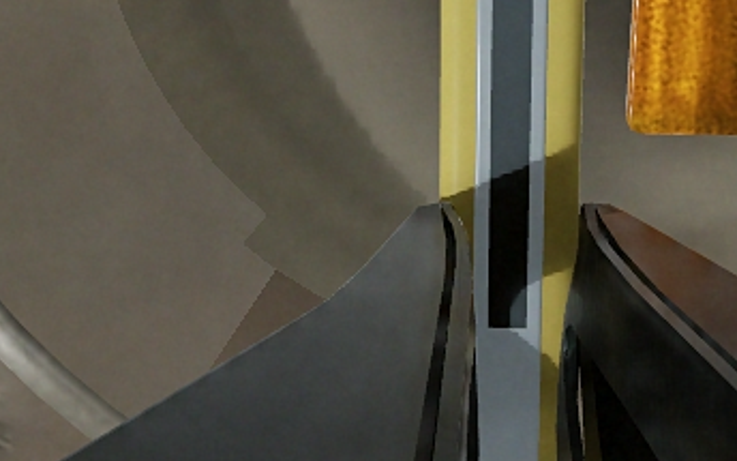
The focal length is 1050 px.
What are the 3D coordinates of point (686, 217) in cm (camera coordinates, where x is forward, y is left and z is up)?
(16.2, -5.0, 0.2)

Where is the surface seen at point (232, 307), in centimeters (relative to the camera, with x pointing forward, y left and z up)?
(14.8, 1.9, -1.1)

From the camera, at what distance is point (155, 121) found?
15.6cm

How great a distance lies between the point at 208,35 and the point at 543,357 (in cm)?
8.7

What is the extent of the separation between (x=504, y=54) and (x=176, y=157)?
0.248ft

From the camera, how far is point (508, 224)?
0.312 feet

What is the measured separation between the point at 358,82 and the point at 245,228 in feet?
0.094

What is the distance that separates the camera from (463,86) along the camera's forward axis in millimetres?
94

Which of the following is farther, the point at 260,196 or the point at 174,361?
the point at 260,196

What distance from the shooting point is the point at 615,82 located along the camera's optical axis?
0.157 meters

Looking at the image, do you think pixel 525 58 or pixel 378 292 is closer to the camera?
pixel 378 292

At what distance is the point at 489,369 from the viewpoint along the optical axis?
98mm

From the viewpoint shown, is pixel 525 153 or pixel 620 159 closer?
pixel 525 153

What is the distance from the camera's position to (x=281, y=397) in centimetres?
4.8

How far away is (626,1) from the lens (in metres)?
0.153

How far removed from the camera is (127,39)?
0.509 feet

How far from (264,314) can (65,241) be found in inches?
1.20
